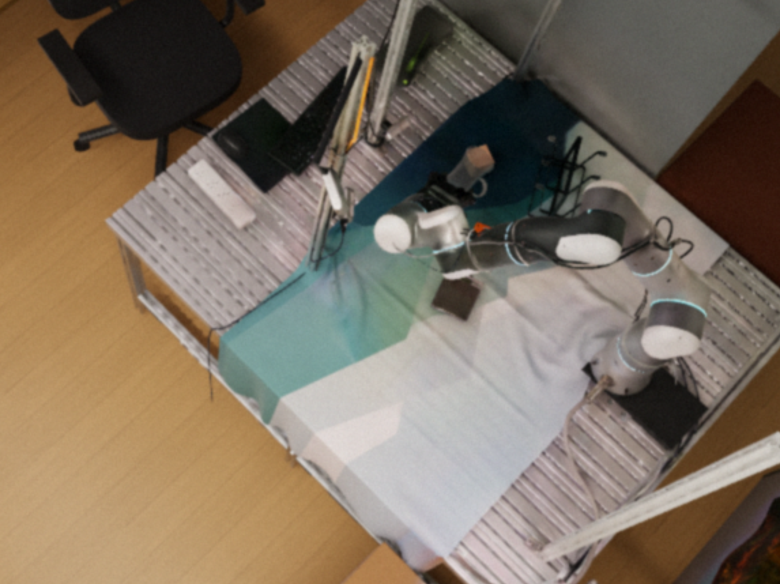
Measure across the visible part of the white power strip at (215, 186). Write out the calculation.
Physical size ~ 23.2 cm
Endpoints: (194, 164), (249, 223)
Size in pixels = sqrt((249 - 194)**2 + (223 - 164)**2) = 81 px
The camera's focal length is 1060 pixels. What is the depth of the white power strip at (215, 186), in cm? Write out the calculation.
Depth = focal length * physical size / size in pixels = 1060 * 23.2 / 81 = 303.6 cm
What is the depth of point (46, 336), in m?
3.573
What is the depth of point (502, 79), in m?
3.126
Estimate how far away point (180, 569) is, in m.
3.329
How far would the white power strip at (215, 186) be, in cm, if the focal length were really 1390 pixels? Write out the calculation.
Depth = focal length * physical size / size in pixels = 1390 * 23.2 / 81 = 398.1 cm
